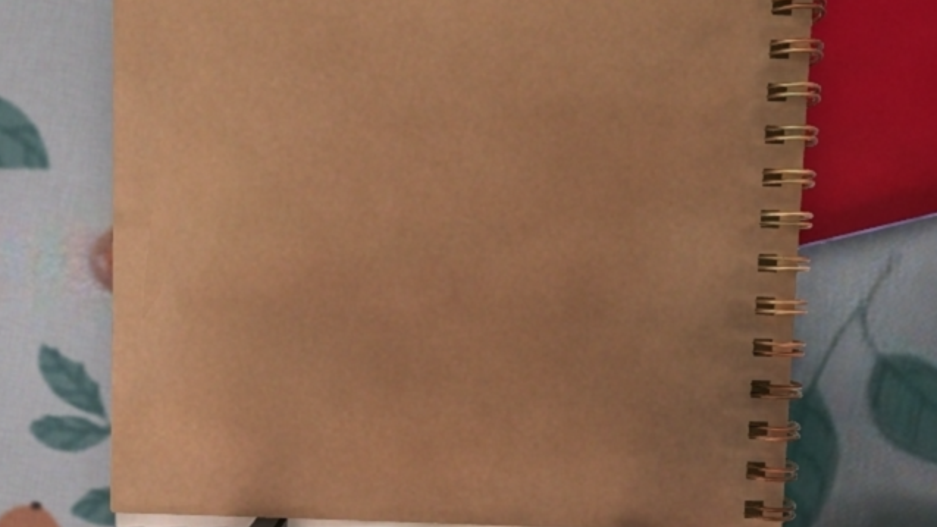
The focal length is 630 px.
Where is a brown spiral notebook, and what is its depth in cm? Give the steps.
Pixel: (527, 137)
Edge pixels: (113, 236), (798, 240)
Span in the image = √((798 − 113)² + (240 − 236)²) = 685 px
True span ≈ 14.6 cm
Distance from the camera = focal length × true span / span in the image = 630 × 14.6 / 685 = 13.4 cm
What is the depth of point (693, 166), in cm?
13.3
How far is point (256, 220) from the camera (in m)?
0.134
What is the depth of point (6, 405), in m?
0.184
